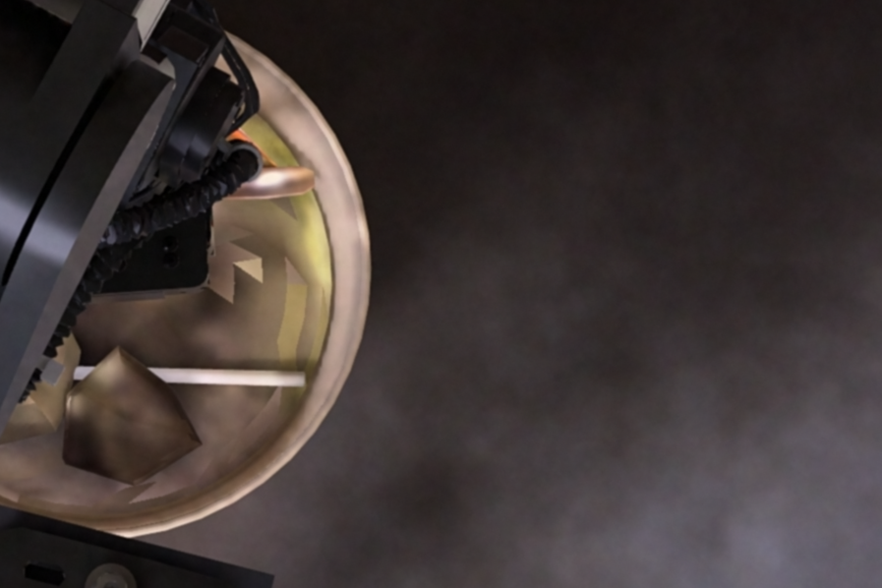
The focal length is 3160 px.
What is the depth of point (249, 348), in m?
1.260
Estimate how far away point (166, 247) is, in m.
1.138
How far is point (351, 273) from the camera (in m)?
1.249
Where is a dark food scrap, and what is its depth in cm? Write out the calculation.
Location: (115, 406)
Opposite edges: (62, 457), (172, 387)
Size in pixels = √((172 − 62)² + (457 − 387)²) = 130 px
Real size ≈ 5.1 cm
Depth = focal length × real size ÷ size in pixels = 3160 × 5.1 ÷ 130 = 124.0 cm
